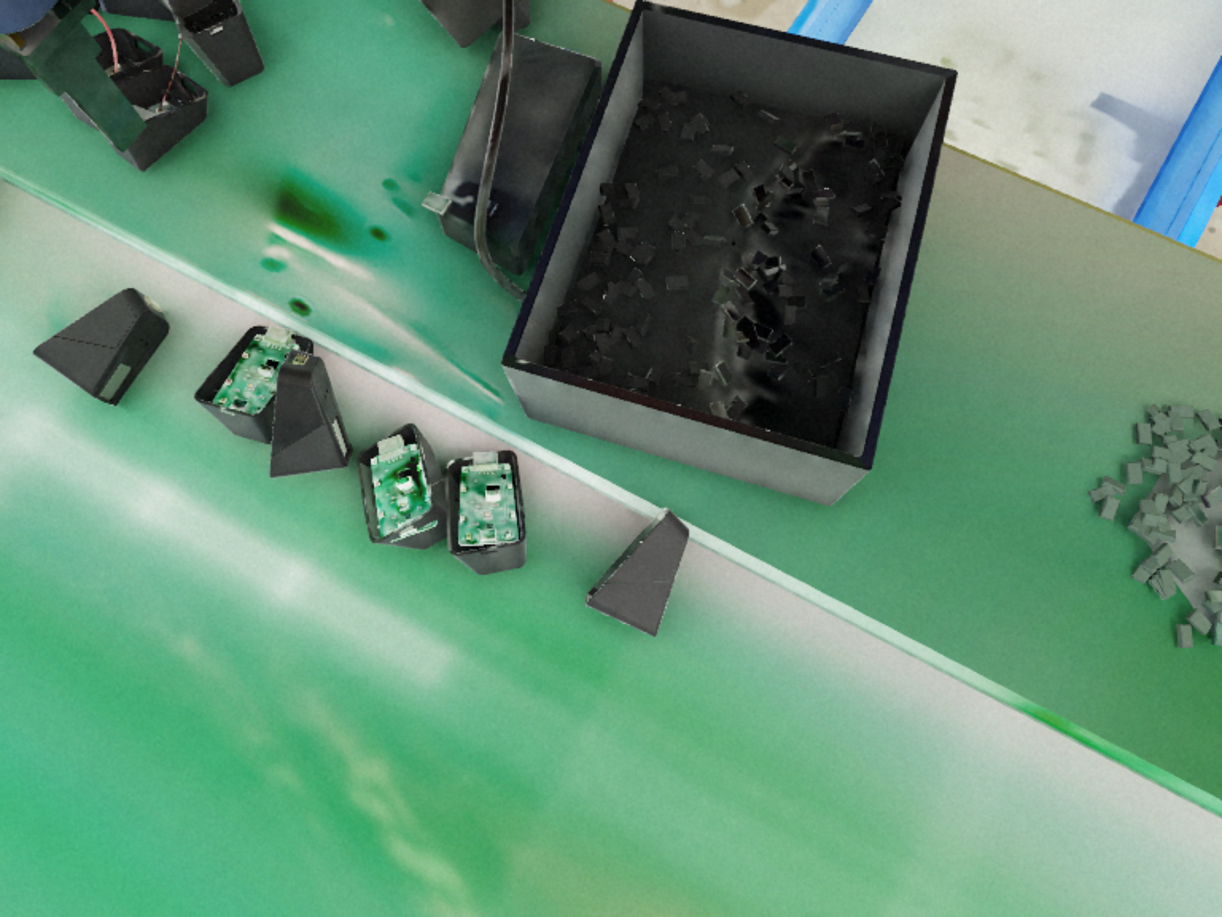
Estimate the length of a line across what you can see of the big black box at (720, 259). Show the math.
Physical span ≈ 24.1 cm
Endpoints: (676, 461), (772, 28)
Span in pixels = √((772 − 676)² + (461 − 28)²) = 444 px
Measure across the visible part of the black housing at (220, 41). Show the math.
Physical span ≈ 3.7 cm
Endpoints: (195, 52), (251, 30)
Span in pixels = √((251 − 195)² + (52 − 30)²) = 60 px
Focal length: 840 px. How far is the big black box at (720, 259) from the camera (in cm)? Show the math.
Depth = focal length × physical span / span in pixels = 840 × 24.1 / 444 = 45.6 cm
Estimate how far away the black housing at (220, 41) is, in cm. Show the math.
Depth = focal length × physical span / span in pixels = 840 × 3.7 / 60 = 51.8 cm
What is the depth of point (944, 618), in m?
0.45
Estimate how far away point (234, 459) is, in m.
0.49
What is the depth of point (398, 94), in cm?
54.8
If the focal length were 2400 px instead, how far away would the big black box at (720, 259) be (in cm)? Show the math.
Depth = focal length × physical span / span in pixels = 2400 × 24.1 / 444 = 130.3 cm
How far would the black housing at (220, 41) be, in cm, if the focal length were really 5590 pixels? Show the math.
Depth = focal length × physical span / span in pixels = 5590 × 3.7 / 60 = 344.7 cm
